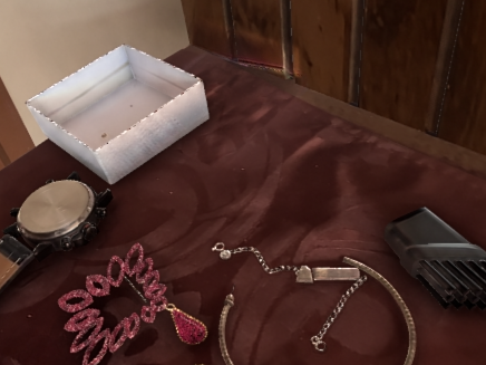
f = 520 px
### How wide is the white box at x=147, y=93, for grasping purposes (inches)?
3.7 inches, roughly.

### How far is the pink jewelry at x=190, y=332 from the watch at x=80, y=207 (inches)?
That's roughly 4.2 inches.

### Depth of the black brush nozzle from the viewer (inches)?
The depth is 8.8 inches.

